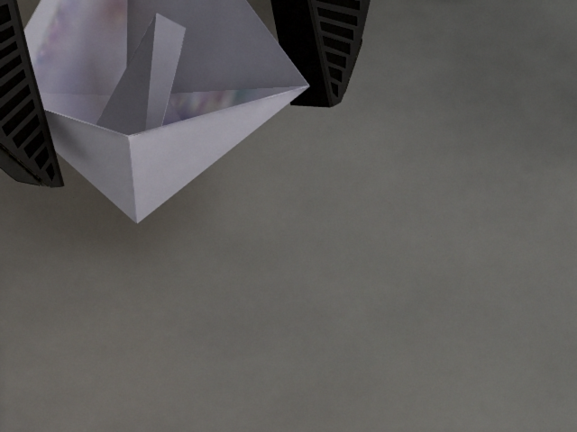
(1) depth from camera for the spot at pixel (x=32, y=20)
Answer in inches.
Solution: 22.7 inches from the camera.
(2) distance from camera to the spot at pixel (x=68, y=145)? Answer in inches.
Solution: 21.2 inches, roughly.
(3) Which of these two is further from the camera: the spot at pixel (x=70, y=98), the spot at pixel (x=16, y=28)?
Solution: The spot at pixel (x=70, y=98) is the farther one.
(4) Give the depth of the spot at pixel (x=238, y=70) relative to the camera. Answer in inches.
Solution: Approximately 23.2 inches.
(5) Compute the depth of the spot at pixel (x=135, y=125) in camera coordinates. Answer in inches.
Solution: That's 21.9 inches.
